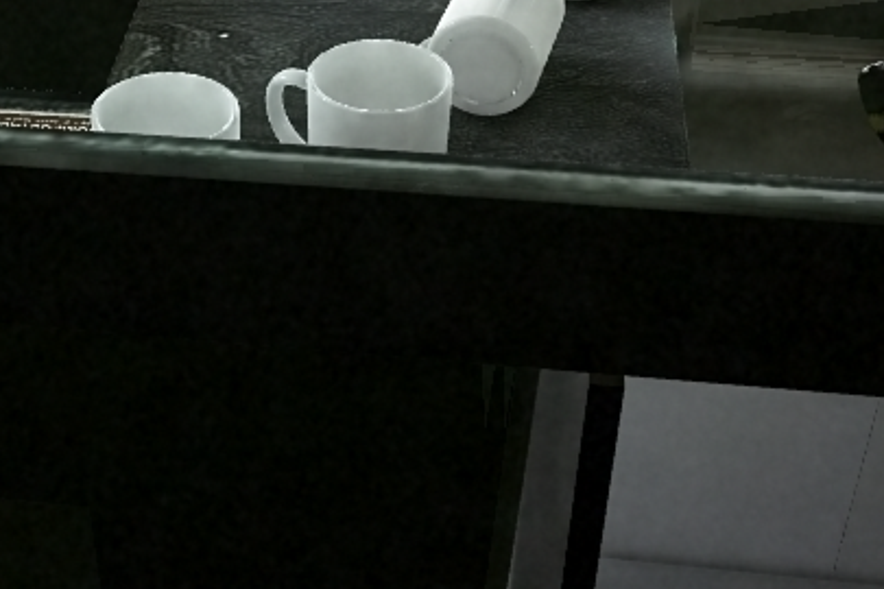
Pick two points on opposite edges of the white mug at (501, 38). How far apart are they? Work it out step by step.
Real size ≈ 6.9 cm
Opposite edges: (449, 4), (543, 65)
Size in the image = √((543 - 449)² + (65 - 4)²) = 112 px
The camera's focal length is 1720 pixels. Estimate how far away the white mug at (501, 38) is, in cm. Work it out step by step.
Distance = focal length · real size / size in the image = 1720 · 6.9 / 112 = 106.0 cm
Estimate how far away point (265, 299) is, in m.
0.87
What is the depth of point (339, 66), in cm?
95.8
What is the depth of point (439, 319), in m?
0.85
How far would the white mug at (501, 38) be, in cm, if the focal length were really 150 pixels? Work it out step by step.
Distance = focal length · real size / size in the image = 150 · 6.9 / 112 = 9.2 cm
